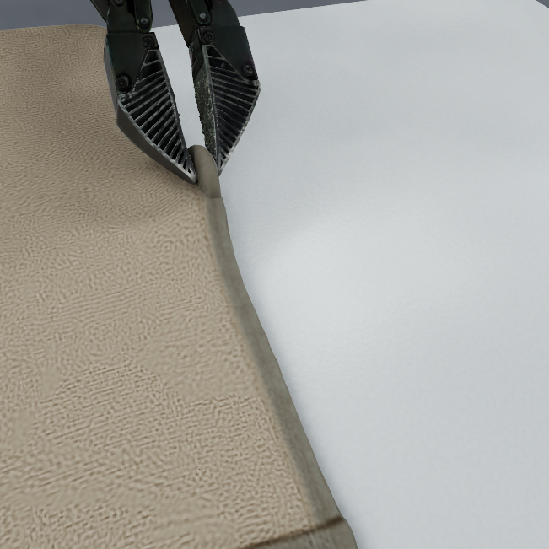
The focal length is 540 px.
depth at the spot at pixel (x=534, y=320) (centimeters): 29.2
greater camera distance (the spot at pixel (x=302, y=47), the spot at pixel (x=287, y=417)): spot at pixel (x=302, y=47)
distance from camera to the spot at pixel (x=382, y=298) (centimeters): 28.4
